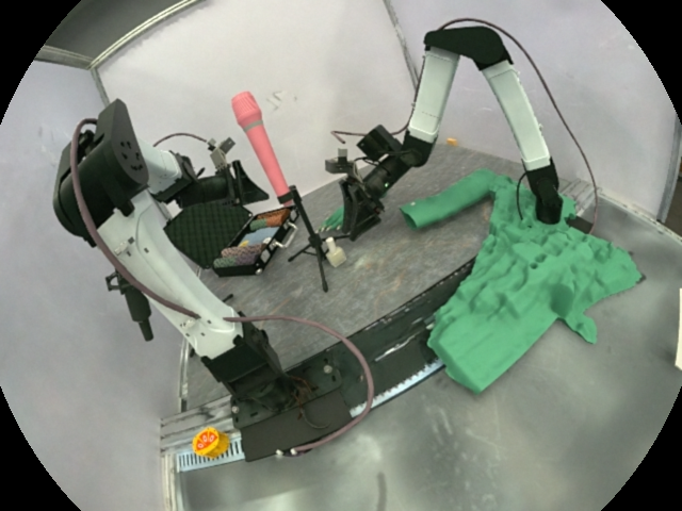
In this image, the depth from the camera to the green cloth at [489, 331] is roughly 12 in.
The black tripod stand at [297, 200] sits 19 in from the camera.
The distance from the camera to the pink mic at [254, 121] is 14 in.
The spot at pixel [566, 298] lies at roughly 10 in from the camera.
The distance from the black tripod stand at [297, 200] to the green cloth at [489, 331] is 16 in.
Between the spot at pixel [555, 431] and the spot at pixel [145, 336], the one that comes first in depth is the spot at pixel [555, 431].
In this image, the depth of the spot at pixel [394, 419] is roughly 11 in.
